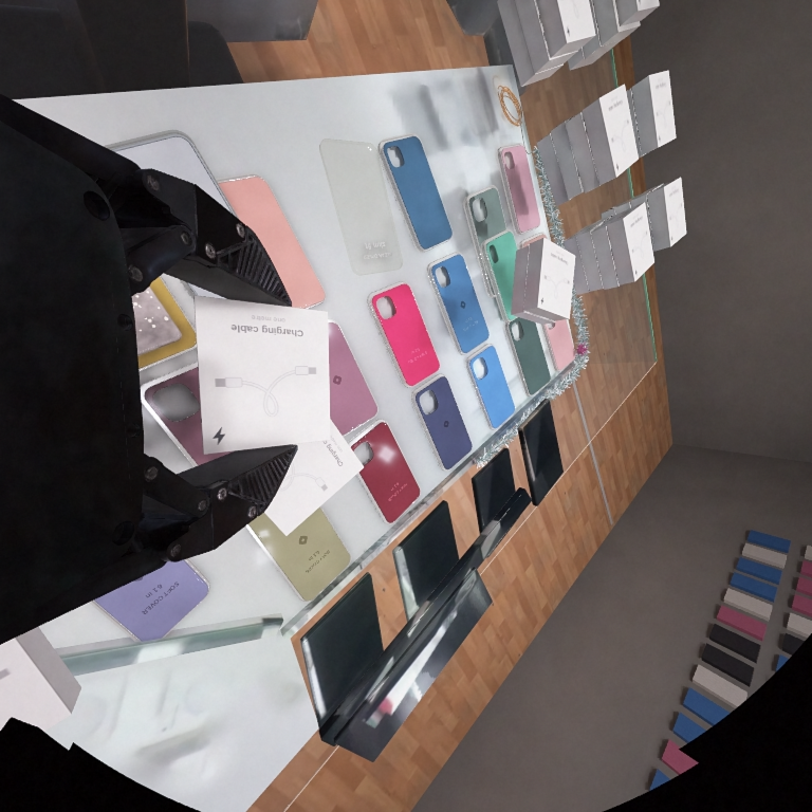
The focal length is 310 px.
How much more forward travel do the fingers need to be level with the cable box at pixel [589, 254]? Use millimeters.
270 millimeters
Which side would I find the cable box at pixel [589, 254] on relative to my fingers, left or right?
right
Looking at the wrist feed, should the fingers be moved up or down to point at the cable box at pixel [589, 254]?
up
